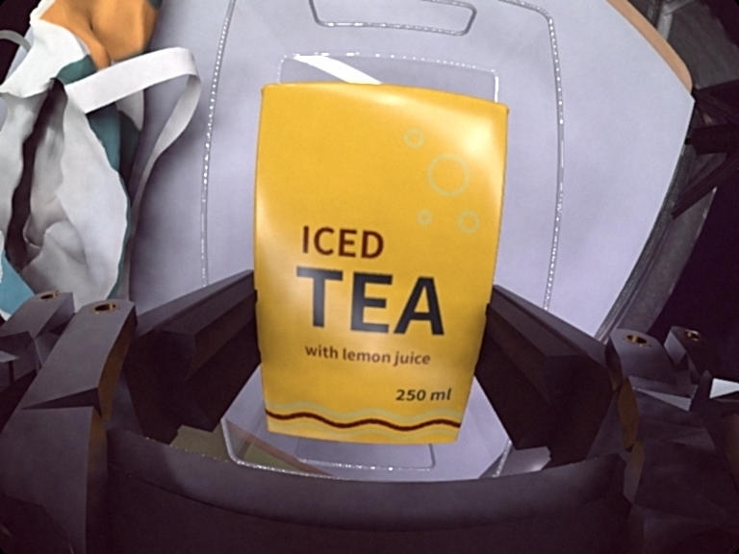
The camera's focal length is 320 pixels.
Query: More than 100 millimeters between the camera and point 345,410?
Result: no
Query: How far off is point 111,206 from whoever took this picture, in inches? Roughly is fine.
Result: 6 inches
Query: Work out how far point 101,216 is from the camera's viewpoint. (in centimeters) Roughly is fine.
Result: 17 centimeters
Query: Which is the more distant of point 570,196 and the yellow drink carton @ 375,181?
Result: point 570,196
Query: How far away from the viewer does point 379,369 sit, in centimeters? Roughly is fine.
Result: 8 centimeters
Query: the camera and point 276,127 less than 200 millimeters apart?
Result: yes
